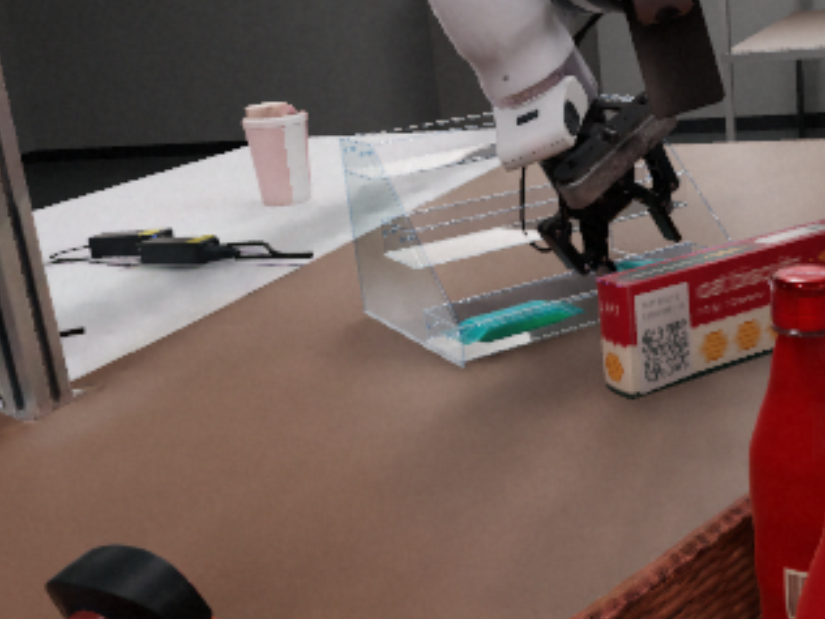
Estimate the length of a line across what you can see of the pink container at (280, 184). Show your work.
Physical size ≈ 16.2 cm
Opposite edges: (274, 102), (280, 205)
Size in the image = √((280 − 274)² + (205 − 102)²) = 103 px
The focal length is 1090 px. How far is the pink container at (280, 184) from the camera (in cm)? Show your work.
Depth = focal length × physical size ÷ size in the image = 1090 × 16.2 ÷ 103 = 171.4 cm
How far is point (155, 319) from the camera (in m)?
1.16
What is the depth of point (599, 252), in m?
1.00
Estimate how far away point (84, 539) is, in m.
0.68
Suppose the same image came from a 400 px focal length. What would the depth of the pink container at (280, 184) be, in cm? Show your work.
Depth = focal length × physical size ÷ size in the image = 400 × 16.2 ÷ 103 = 62.9 cm
